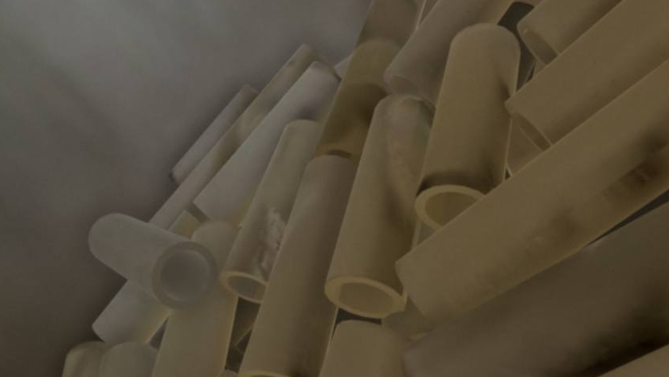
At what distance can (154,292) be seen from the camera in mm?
136

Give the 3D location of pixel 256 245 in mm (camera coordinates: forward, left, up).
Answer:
(146, 20, -15)

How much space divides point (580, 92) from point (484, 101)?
2.1 centimetres

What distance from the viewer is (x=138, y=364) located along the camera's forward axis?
154 millimetres

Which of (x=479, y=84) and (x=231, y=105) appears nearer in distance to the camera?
(x=479, y=84)

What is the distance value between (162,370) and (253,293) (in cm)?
3.1

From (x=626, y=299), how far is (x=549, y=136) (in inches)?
1.57

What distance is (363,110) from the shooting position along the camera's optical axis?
157 millimetres

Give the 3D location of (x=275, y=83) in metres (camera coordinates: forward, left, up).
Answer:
(0.203, 0.021, 0.037)

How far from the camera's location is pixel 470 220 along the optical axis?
10.0 centimetres

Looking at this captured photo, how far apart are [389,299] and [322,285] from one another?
0.015m

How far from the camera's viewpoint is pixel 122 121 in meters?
0.220

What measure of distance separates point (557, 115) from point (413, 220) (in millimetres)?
36

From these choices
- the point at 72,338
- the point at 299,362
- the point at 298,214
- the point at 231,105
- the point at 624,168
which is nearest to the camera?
the point at 624,168

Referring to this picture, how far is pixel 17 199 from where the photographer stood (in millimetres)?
195

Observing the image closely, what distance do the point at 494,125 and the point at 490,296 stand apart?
0.039 m

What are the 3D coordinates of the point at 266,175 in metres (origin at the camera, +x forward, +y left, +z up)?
(0.162, 0.019, 0.004)

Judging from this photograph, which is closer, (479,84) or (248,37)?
(479,84)

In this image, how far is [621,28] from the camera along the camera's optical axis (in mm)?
106

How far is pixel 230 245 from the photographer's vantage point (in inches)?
6.49

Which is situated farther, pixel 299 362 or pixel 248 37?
pixel 248 37

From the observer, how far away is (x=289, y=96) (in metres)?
0.187

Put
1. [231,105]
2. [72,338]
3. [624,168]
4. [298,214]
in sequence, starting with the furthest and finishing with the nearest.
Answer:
[231,105] → [72,338] → [298,214] → [624,168]
